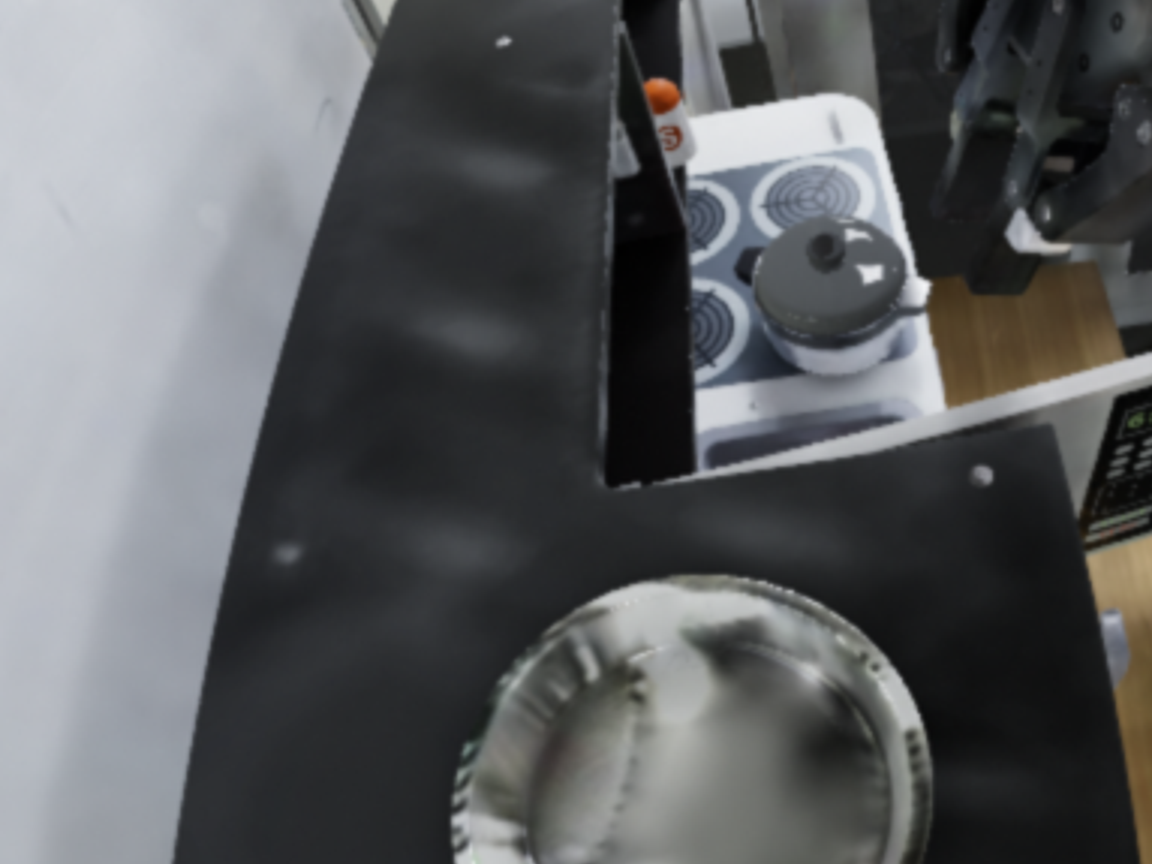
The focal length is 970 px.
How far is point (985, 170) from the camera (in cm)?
29.9
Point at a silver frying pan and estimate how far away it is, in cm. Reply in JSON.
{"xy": [789, 808], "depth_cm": 23.4}
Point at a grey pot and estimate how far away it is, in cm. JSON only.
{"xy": [804, 353], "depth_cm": 73.7}
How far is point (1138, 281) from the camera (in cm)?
156.4
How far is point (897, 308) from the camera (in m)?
0.711
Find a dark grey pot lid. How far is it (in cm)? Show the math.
Pixel: (831, 296)
Edge pixels: (755, 275), (907, 275)
Size in the image = 907 − 755 = 152 px
Physical size ≈ 11.7 cm
Distance = focal length × physical size ÷ size in the image = 970 × 11.7 ÷ 152 = 74.7 cm
